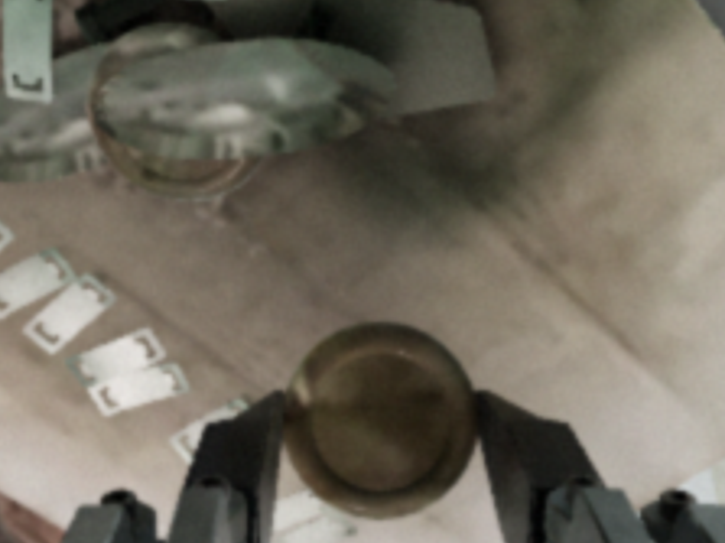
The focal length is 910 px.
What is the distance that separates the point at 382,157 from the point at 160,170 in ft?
0.180

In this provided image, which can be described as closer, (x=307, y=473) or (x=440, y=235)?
(x=307, y=473)

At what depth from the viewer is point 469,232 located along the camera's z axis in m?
0.240

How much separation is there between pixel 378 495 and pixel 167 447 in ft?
0.350

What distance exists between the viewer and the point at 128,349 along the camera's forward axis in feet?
0.840

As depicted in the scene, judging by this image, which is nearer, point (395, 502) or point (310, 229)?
point (395, 502)

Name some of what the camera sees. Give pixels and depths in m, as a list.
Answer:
- round disc [365, 388]: 0.192 m

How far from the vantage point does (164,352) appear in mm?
258

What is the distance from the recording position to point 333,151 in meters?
0.228

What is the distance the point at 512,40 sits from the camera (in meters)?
0.215

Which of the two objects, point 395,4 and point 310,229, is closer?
point 395,4

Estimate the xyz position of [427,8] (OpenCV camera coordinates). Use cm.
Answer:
(1.4, -5.8, 20.4)

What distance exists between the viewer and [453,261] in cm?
24.4

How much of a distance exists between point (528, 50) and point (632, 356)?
3.75 inches

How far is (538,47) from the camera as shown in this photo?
0.707 ft

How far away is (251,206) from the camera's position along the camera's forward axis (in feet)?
0.774

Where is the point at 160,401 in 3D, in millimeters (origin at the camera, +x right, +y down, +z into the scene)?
(-60, 39, 268)

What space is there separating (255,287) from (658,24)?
12.0 cm
